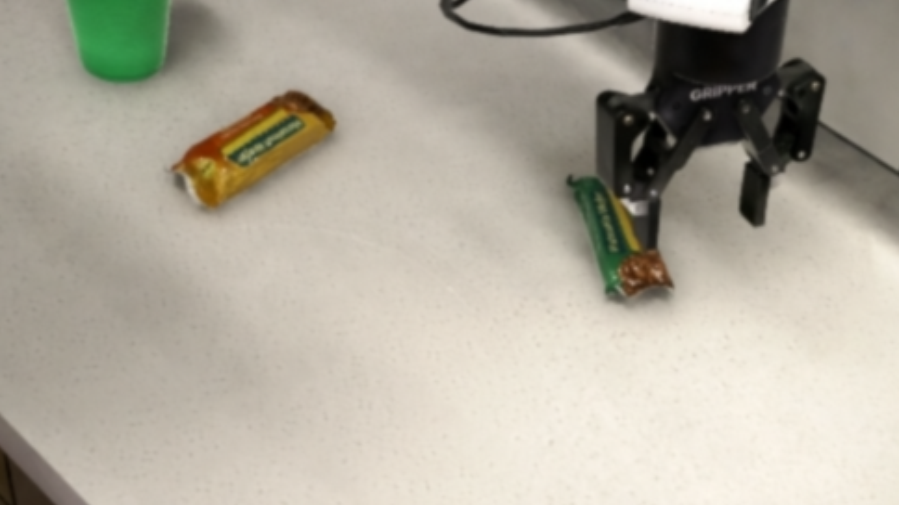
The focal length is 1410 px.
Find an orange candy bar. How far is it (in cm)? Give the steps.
Position in the image: (242, 147)
Edge pixels: (236, 122), (267, 174)
Span in the image = √((267 - 236)² + (174 - 122)²) = 61 px
Real span ≈ 4.2 cm
Depth = focal length × real span / span in the image = 1410 × 4.2 / 61 = 97.1 cm
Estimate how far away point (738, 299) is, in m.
0.962
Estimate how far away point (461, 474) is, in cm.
81.0
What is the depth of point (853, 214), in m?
1.055
